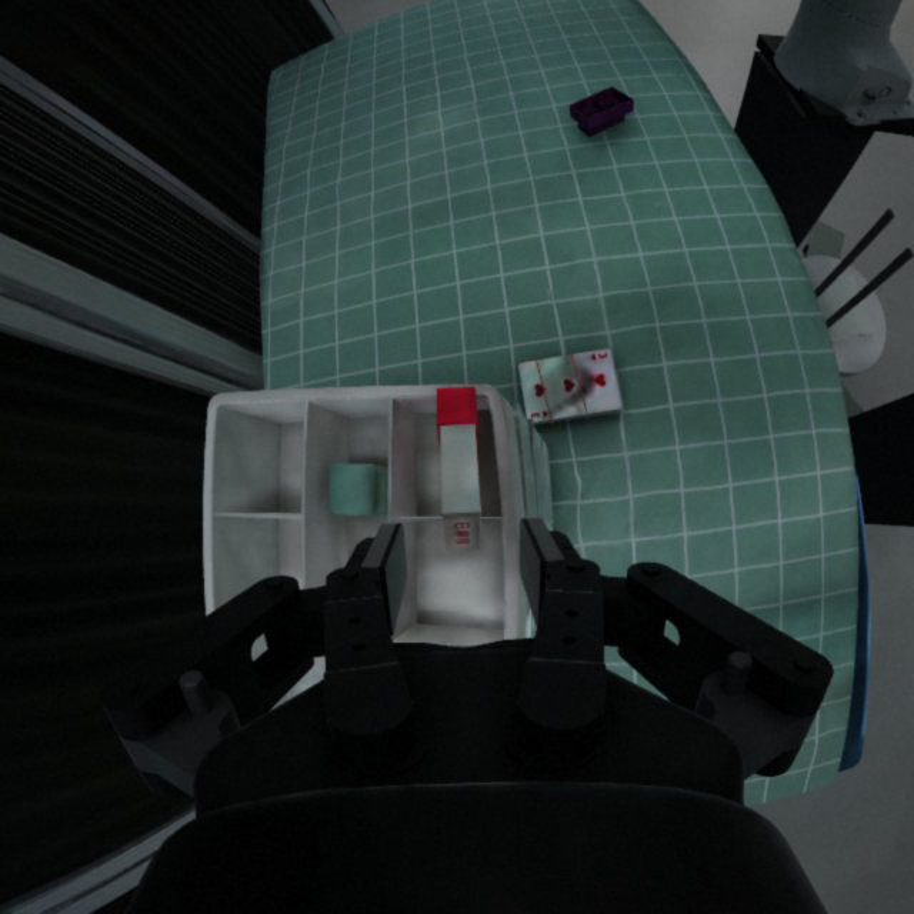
Which direction and how far sideways to align the fingertips with the spot at pixel x=210, y=452, in inches? With respect to the gripper tips, the lateral displacement of the spot at pixel x=210, y=452 is 5.0 inches left.
Say whether the light green cube is left of the gripper. Write 1 for yes and 0 for no. 1
What is the fingertip distance to the spot at pixel x=766, y=276, in inches? The separation between the fingertips and the spot at pixel x=766, y=276 measures 16.6 inches.
